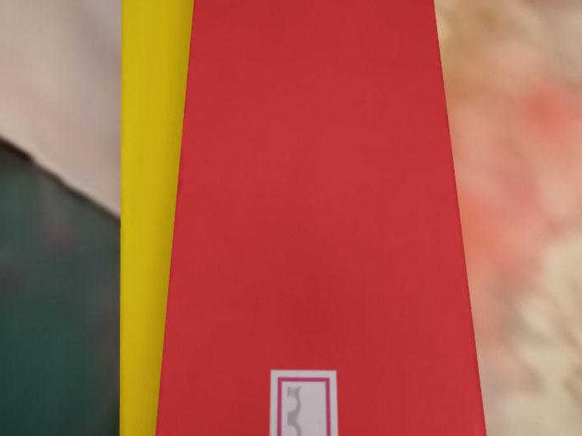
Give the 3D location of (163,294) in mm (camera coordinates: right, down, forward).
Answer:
(-33, 20, 147)

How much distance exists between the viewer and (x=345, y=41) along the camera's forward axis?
0.562ft

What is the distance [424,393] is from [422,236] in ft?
0.129

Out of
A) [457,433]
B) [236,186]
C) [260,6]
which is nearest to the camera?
[457,433]

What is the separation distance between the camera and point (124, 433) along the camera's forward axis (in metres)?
0.134

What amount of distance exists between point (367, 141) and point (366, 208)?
2.0cm

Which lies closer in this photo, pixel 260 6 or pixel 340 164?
pixel 340 164

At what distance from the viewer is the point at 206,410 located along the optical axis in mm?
129

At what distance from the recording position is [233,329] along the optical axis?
0.136 meters

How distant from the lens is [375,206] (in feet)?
0.492

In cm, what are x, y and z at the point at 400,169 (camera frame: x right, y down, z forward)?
(3.0, -1.3, 15.5)

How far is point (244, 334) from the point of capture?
0.136 meters

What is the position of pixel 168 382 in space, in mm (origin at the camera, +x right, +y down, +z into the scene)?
(-29, 38, 131)

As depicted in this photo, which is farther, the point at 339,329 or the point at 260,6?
the point at 260,6

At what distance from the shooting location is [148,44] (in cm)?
17.9

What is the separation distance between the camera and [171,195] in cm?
15.8

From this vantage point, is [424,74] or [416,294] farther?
[424,74]

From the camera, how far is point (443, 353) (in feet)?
0.444

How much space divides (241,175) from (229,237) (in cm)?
1.8

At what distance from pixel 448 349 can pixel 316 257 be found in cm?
3.9

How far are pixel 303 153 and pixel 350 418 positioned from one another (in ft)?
0.229

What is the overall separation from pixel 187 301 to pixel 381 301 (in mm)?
48

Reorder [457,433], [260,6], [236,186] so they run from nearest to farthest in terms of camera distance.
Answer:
[457,433] < [236,186] < [260,6]
